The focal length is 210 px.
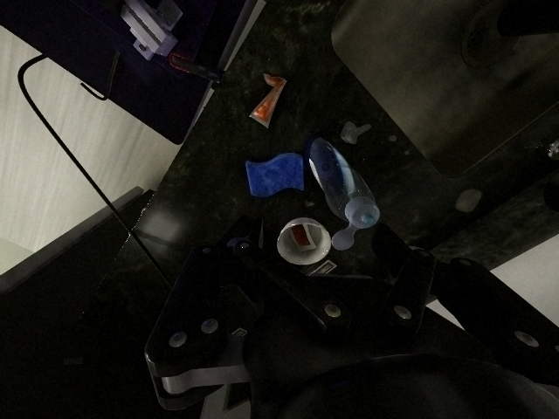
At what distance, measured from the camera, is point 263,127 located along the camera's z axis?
38.6cm

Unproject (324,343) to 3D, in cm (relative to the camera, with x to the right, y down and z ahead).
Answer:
(1.4, 4.3, 6.7)

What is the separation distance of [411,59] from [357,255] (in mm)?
458

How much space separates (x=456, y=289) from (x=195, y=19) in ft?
1.80

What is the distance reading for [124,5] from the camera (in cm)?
35.2

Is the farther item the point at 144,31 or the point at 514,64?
the point at 514,64

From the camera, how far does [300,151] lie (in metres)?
0.41

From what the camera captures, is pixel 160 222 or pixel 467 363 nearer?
pixel 467 363

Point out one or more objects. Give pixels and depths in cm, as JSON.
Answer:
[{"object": "sauce packet", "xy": [301, 239], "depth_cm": 50.0}, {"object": "blue sponge", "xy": [279, 179], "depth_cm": 41.6}, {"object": "bottle", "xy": [334, 171], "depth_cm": 23.7}]

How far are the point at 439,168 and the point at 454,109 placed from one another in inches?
5.79

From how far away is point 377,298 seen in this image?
0.283 ft

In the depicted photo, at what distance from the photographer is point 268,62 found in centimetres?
33.8

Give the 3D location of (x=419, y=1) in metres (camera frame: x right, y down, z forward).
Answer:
(0.273, -0.405, 0.406)

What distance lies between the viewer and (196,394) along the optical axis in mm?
69

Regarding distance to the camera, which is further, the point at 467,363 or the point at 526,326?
the point at 526,326

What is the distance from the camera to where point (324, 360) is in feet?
0.20

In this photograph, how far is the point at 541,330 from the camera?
74 mm

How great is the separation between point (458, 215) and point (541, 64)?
0.34 meters
